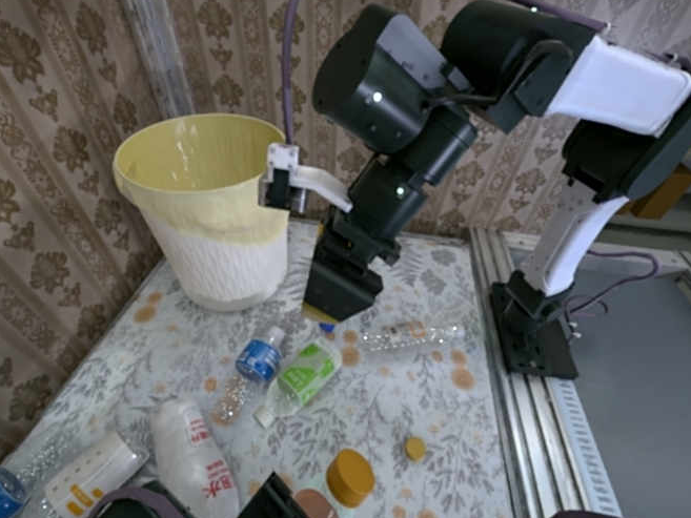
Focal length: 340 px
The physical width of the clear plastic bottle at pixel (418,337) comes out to 5.8 cm.
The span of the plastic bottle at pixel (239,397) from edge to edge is 5.7 cm.
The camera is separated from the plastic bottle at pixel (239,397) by 49.9 cm.
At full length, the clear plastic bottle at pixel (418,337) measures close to 16.8 cm.
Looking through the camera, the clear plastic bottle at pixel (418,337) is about 58.9 cm away.
